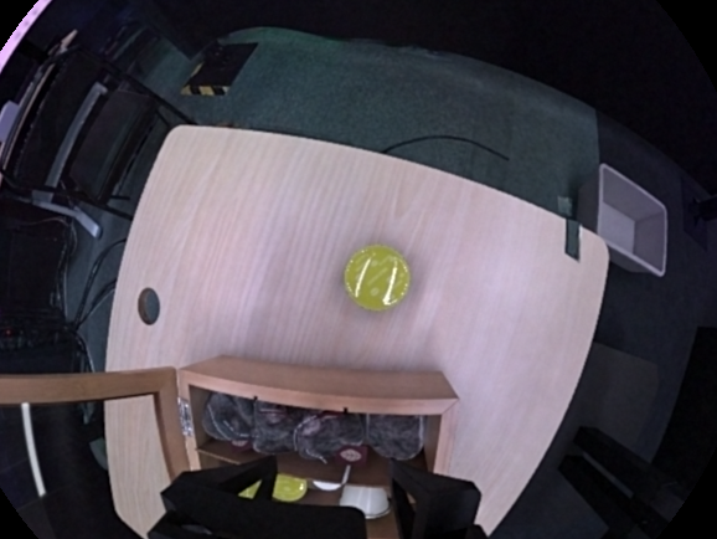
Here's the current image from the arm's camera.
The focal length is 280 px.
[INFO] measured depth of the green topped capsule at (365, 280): 223 mm
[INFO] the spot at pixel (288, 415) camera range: 193 mm
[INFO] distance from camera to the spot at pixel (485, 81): 897 mm
